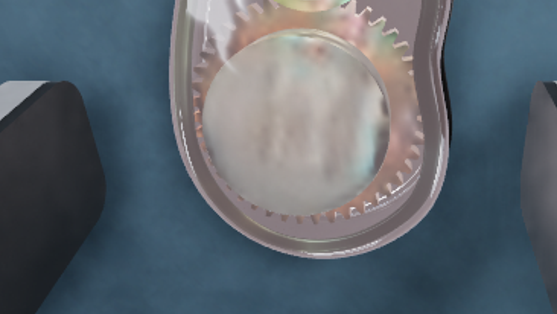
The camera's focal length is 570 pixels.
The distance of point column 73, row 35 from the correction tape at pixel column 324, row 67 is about 0.044 metres.
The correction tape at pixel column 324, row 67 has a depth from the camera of 0.076 metres.
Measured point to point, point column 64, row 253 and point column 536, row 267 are 0.074 metres apart.
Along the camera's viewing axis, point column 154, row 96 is 0.099 metres out.
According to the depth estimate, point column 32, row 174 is 0.074 metres from the camera.
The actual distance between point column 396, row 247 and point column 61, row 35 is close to 0.065 metres.
